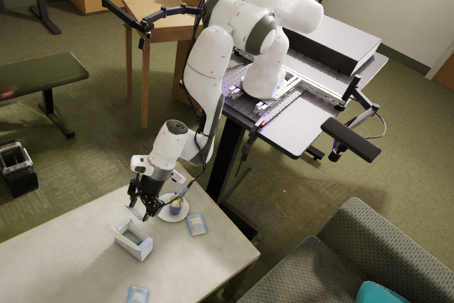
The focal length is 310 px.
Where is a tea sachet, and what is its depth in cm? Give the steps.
Pixel: (137, 297)
Endpoints: (127, 298), (147, 302)
Size in the image = sqrt((147 - 127)^2 + (302 - 298)^2) = 20 px
Actual size ≈ 6.8 cm
Distance = focal length * actual size / size in the image = 310 * 6.8 / 20 = 105.4 cm
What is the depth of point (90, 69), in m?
2.670
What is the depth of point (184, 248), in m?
1.181
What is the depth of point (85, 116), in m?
2.271
